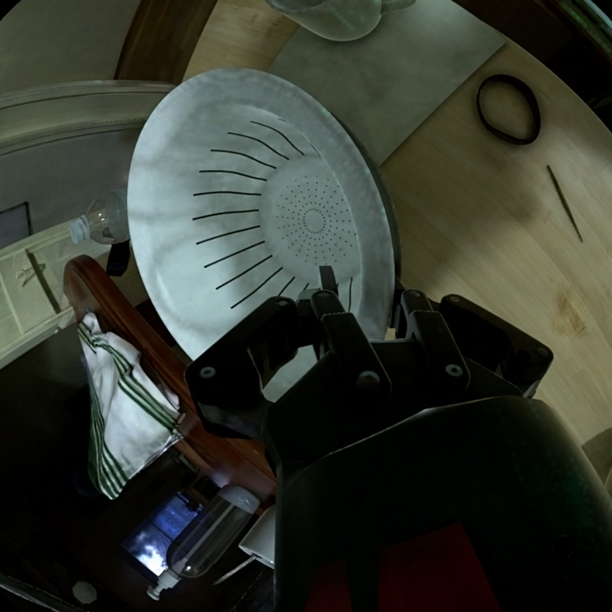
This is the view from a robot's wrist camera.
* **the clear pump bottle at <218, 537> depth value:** 33.7 cm
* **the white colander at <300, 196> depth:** 30.4 cm
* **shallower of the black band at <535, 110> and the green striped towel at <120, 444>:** The black band
